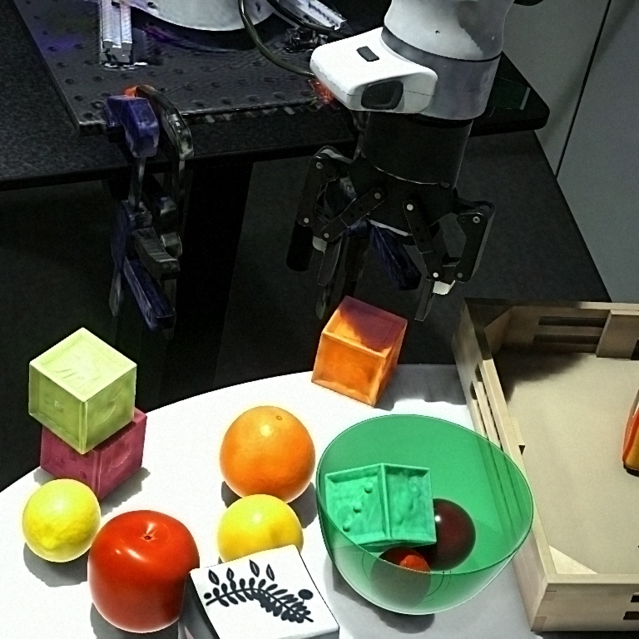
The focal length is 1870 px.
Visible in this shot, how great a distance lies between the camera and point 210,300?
1.836m

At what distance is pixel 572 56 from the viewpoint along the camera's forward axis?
9.789 feet

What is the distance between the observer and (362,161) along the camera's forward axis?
1.394 metres

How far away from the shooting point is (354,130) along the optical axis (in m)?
1.664

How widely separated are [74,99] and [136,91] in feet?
0.173

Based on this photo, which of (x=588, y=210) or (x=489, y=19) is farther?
(x=588, y=210)

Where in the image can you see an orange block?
(354, 326)

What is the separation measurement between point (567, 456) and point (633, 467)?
0.051m

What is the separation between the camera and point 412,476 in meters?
1.306

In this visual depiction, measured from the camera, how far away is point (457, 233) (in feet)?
9.559

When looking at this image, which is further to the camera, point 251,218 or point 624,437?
point 251,218

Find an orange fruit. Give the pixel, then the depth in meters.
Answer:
(273, 447), 1.324 meters

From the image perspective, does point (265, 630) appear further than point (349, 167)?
No

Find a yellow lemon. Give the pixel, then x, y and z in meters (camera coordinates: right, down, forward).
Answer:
(71, 515), at (-0.168, 0.132, 1.264)

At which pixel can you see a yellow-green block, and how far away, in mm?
(101, 400), 1292 mm

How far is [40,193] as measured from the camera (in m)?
2.818

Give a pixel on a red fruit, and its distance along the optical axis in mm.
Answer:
(146, 596), 1216 mm

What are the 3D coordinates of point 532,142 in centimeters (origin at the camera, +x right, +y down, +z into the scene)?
(35.6, -29.6, 314.1)

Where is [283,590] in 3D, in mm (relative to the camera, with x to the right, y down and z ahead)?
(-23, 174, 1206)

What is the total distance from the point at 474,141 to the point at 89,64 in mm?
1543

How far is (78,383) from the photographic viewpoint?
128.4cm

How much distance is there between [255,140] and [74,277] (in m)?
1.102
